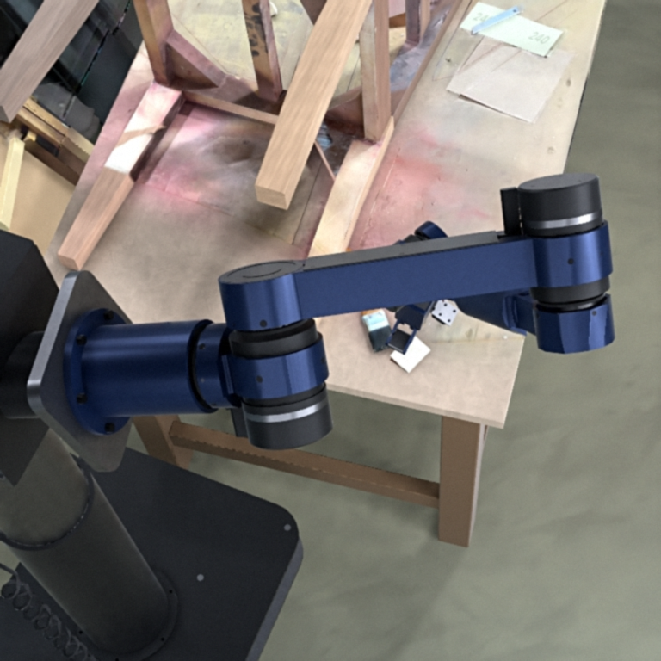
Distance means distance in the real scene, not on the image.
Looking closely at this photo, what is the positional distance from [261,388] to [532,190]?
307 mm

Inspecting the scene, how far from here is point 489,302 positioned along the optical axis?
4.037ft

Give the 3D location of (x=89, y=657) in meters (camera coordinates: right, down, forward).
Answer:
(-0.433, 0.589, 2.195)

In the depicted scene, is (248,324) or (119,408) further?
(119,408)

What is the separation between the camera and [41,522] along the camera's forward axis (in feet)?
5.47

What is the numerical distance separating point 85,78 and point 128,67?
14.5cm

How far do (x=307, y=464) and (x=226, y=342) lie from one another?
1.42 m

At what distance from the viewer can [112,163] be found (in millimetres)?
2149

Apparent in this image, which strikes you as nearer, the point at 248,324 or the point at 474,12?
the point at 248,324

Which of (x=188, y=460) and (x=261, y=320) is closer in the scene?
(x=261, y=320)

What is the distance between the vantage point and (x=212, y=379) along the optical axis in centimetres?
115.8

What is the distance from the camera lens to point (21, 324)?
4.088 feet

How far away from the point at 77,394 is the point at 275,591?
3.862 ft

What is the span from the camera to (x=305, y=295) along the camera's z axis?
112.7 cm

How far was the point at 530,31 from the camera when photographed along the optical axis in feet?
7.48

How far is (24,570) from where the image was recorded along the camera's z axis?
2.34m

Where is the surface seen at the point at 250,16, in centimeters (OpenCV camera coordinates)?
(-13.3, -51.8, 201.2)

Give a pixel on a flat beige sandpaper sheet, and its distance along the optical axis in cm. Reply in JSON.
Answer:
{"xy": [529, 85], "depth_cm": 221.9}
